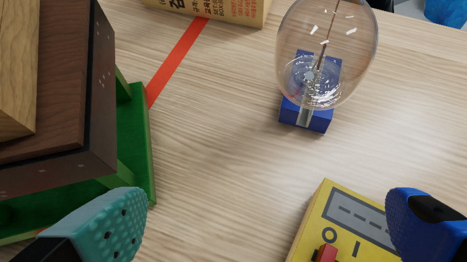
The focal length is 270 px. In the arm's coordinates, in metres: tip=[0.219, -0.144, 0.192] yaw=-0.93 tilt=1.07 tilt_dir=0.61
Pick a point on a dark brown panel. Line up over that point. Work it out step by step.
Dark brown panel: at (54, 135)
Where the gripper would land: (258, 240)
Gap right in the picture: about -0.106 m
Gap up in the picture: about 0.034 m
Picture right, in the arm's axes = (cos(yaw), sin(yaw)) = (cos(-0.93), sin(-0.93)) = (0.598, -0.802)
Picture up, in the arm's axes = (-sin(yaw), cos(yaw)) = (0.802, 0.598)
Move = gap right * picture right + gap up * picture up = -0.106 * (0.598, -0.802) + 0.034 * (0.802, 0.598) = (-0.036, 0.105) m
Target = tip + move = (0.219, -0.144) + (-0.036, 0.105) = (0.183, -0.039) m
Length of the move = sqrt((-0.036)^2 + 0.105^2) = 0.111 m
Lined up to begin with (within 0.02 m)? 0.111 >= 0.02, so no
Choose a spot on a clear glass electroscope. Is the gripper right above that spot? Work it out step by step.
Clear glass electroscope: at (340, 51)
Where the gripper would land: (258, 240)
Gap right in the picture: about 0.057 m
Gap up in the picture: about 0.116 m
Picture right, in the arm's axes = (cos(yaw), sin(yaw)) = (cos(-0.93), sin(-0.93)) = (0.598, -0.802)
Picture up, in the arm's axes = (-sin(yaw), cos(yaw)) = (0.802, 0.598)
Move = gap right * picture right + gap up * picture up = 0.057 * (0.598, -0.802) + 0.116 * (0.802, 0.598) = (0.127, 0.024) m
Target = tip + move = (0.219, -0.144) + (0.127, 0.024) = (0.346, -0.120) m
Length of the move = sqrt(0.127^2 + 0.024^2) = 0.129 m
Lined up (within 0.02 m)? 0.129 >= 0.02, so no
